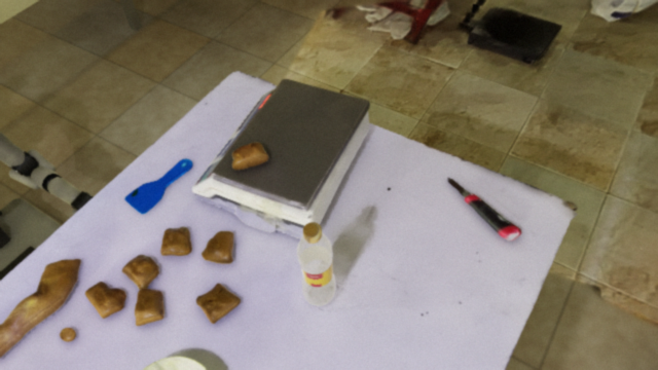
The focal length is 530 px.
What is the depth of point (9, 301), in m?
1.077
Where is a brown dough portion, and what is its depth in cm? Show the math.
Pixel: (242, 156)
Edges: (233, 160), (265, 150)
Size in the image = sqrt((265 - 233)**2 + (160 - 150)**2) = 34 px
True size ~ 7.0 cm
Depth = focal length * true size / size in the image = 530 * 7.0 / 34 = 109.1 cm
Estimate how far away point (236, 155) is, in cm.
111.3
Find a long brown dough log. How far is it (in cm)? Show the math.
Pixel: (44, 298)
Edges: (25, 297), (49, 315)
Size in the image = sqrt((49 - 25)**2 + (315 - 297)**2) = 30 px
True size ~ 6.1 cm
Depth = focal length * true size / size in the image = 530 * 6.1 / 30 = 107.8 cm
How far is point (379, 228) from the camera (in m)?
1.150
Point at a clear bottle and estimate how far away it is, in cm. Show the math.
Pixel: (315, 292)
Edges: (302, 271), (332, 267)
Size in the image = sqrt((332 - 302)**2 + (271 - 267)**2) = 30 px
True size ~ 5.6 cm
Depth = focal length * true size / size in the image = 530 * 5.6 / 30 = 98.9 cm
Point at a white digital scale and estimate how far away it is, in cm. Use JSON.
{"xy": [324, 145], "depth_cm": 115.3}
